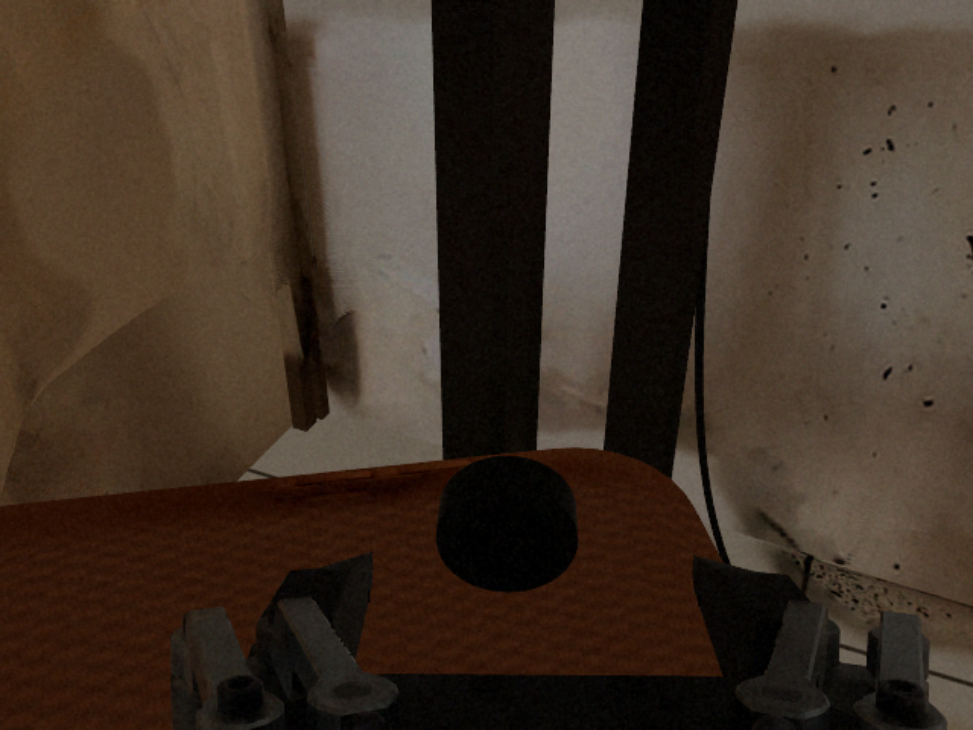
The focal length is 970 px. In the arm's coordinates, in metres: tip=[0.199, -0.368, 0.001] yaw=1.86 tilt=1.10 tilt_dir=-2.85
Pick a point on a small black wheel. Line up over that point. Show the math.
Small black wheel: pixel (519, 531)
Where the gripper would land: (524, 701)
Offset right in the picture ≈ -0.002 m
Offset up in the picture ≈ 0.039 m
Picture right, in the arm's axes = (cos(yaw), sin(yaw)) = (cos(1.86), sin(1.86)) = (-0.285, 0.958)
Picture up, in the arm's axes = (-sin(yaw), cos(yaw)) = (-0.958, -0.285)
Move = offset right × picture right + offset up × picture up = -0.002 × (-0.285, 0.958) + 0.039 × (-0.958, -0.285) = (-0.037, -0.013) m
New position = tip + move = (0.199, -0.368) + (-0.037, -0.013) = (0.162, -0.381) m
Distance to move = √((-0.037)² + (-0.013)²) = 0.039 m
Lined up to begin with (within 0.02 m)? 0.039 ≥ 0.02, so no
